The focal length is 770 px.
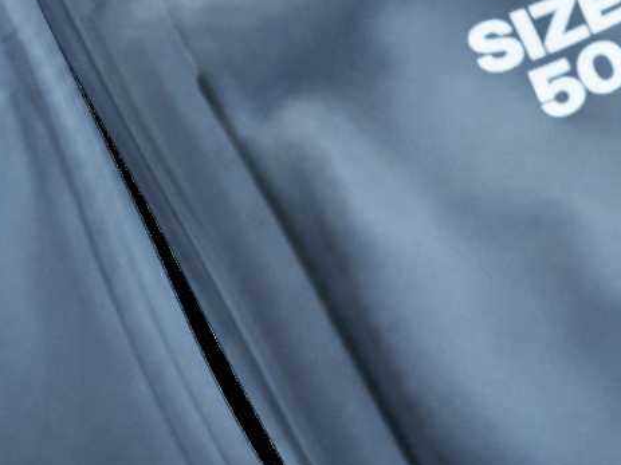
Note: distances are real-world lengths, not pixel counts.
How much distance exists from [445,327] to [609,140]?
0.057m

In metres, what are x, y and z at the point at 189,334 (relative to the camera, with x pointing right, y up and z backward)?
(-0.026, -0.022, -0.170)

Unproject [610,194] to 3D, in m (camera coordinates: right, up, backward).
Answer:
(0.063, 0.008, -0.157)

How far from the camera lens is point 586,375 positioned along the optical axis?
149 mm

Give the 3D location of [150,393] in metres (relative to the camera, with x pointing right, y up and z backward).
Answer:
(-0.033, -0.034, -0.165)

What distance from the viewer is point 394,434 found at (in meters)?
0.156

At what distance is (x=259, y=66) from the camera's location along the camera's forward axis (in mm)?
163

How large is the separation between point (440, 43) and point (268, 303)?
0.220ft

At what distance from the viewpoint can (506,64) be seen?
168 millimetres

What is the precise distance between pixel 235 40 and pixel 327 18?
0.020 metres

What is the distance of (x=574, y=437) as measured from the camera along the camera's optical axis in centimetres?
14.7

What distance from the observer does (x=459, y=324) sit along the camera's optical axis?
15.1cm

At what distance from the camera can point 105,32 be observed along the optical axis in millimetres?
173

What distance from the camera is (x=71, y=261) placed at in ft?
0.555

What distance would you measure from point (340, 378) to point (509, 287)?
3.9cm

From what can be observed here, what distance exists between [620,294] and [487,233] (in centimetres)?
2.9

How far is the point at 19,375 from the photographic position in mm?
165
